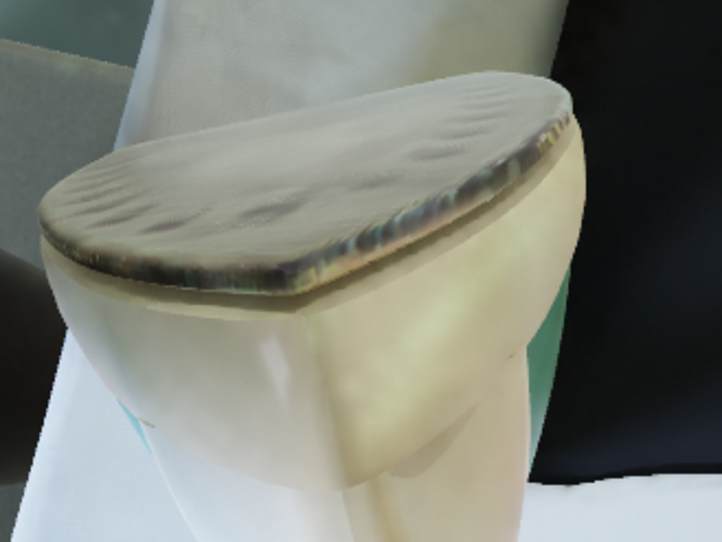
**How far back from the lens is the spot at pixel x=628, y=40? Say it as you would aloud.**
Three hundred sixty-seven millimetres

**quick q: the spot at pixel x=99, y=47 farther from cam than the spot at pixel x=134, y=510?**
Yes

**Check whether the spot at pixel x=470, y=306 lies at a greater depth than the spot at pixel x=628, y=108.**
No

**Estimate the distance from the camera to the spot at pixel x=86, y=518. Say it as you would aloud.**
Three hundred fifty-eight millimetres

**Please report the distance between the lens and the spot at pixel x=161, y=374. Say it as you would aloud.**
One hundred thirty-nine millimetres

